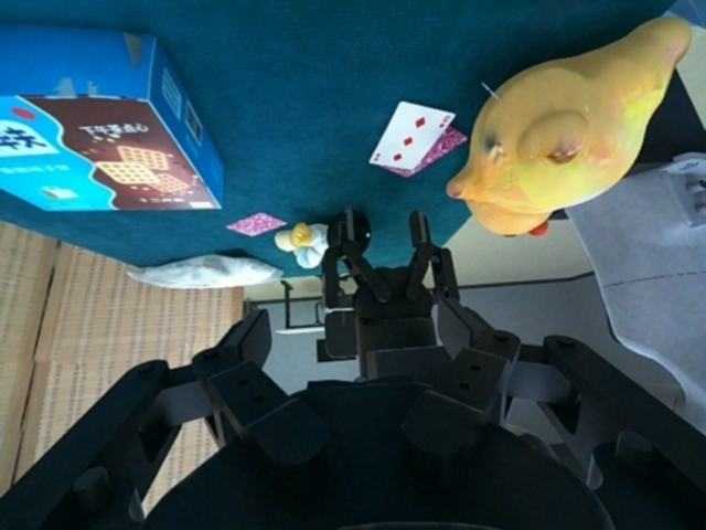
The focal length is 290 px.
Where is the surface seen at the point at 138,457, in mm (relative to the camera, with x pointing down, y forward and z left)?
(50, 75, 56)

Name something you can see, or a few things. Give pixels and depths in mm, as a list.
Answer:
- yellow plush toy (532, 137): 175 mm
- playing card (398, 151): 313 mm
- cookie box (56, 154): 207 mm
- white plastic bag (218, 269): 597 mm
- flat pink rectangle (255, 229): 494 mm

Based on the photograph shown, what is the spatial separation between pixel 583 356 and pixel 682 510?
0.040 metres

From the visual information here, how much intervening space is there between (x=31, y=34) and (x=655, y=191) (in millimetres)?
611

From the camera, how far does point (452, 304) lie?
0.434ft

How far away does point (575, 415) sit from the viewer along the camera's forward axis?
9.0 cm

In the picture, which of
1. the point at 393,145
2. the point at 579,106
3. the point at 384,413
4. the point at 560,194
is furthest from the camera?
the point at 393,145

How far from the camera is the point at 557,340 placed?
0.094 m

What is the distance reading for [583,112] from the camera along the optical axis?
0.176m

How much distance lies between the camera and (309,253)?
1.523ft

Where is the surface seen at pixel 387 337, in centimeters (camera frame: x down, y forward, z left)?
(6.1, 24.1, -2.9)

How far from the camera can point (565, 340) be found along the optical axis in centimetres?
9.3

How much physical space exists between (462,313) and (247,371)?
88 millimetres

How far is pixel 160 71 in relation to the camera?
18.8 cm

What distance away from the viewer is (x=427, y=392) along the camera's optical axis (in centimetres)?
6.5

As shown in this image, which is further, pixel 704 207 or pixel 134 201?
pixel 704 207

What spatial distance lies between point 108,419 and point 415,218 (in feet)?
0.940

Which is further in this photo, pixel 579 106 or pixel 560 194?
pixel 560 194
